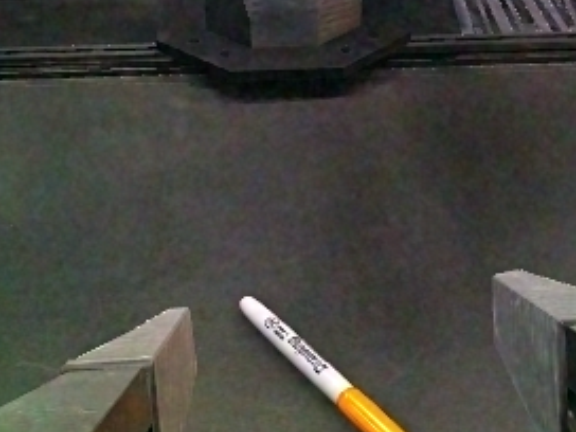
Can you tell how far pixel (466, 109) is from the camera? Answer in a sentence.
The depth of pixel (466, 109) is 0.673 m.

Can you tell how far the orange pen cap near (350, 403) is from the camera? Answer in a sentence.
The depth of the orange pen cap near (350, 403) is 0.423 m.

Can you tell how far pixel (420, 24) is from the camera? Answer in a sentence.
The depth of pixel (420, 24) is 0.802 m.

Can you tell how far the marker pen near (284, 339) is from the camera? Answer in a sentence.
The depth of the marker pen near (284, 339) is 0.462 m.

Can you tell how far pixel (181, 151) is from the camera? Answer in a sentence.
The depth of pixel (181, 151) is 0.632 m.

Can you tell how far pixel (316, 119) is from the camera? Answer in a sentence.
The depth of pixel (316, 119) is 0.664 m.

